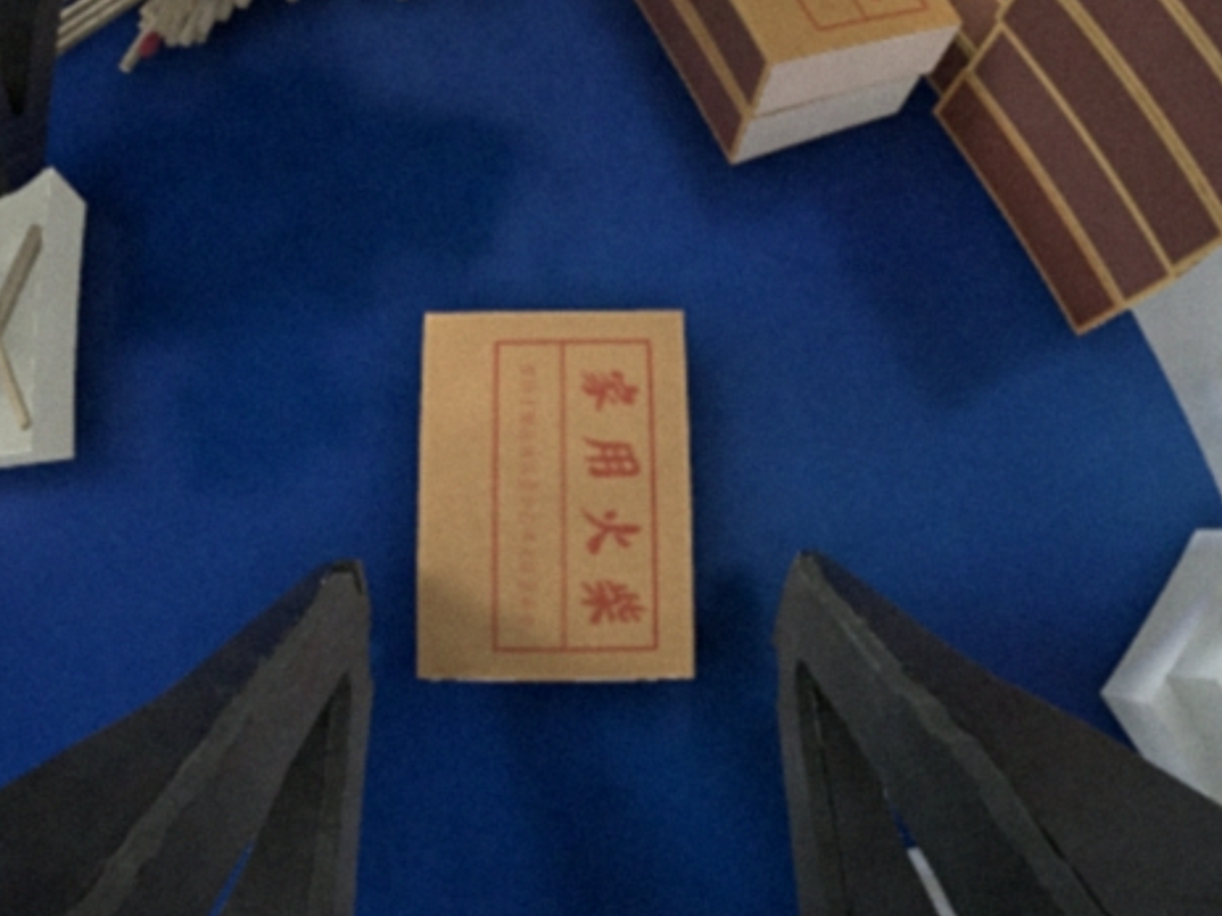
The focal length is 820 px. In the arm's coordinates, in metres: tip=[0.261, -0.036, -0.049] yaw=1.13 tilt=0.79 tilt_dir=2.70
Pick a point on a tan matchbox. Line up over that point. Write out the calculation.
Tan matchbox: at (581, 442)
Where the gripper would land: (572, 598)
Gap right in the image ≈ 0.001 m
Gap up in the image ≈ 0.021 m
Image right, in the arm's axes = (cos(yaw), sin(yaw)) = (cos(1.13), sin(1.13)) = (0.427, 0.904)
Image up, in the arm's axes = (-sin(yaw), cos(yaw)) = (-0.904, 0.427)
Move = gap right × image right + gap up × image up = 0.001 × (0.427, 0.904) + 0.021 × (-0.904, 0.427) = (-0.019, 0.010) m
Target = tip + move = (0.261, -0.036) + (-0.019, 0.010) = (0.242, -0.026) m
Distance to move = √((-0.019)² + 0.010²) = 0.021 m
Lined up before the move (within 0.02 m)? 0.021 ≥ 0.02, so no
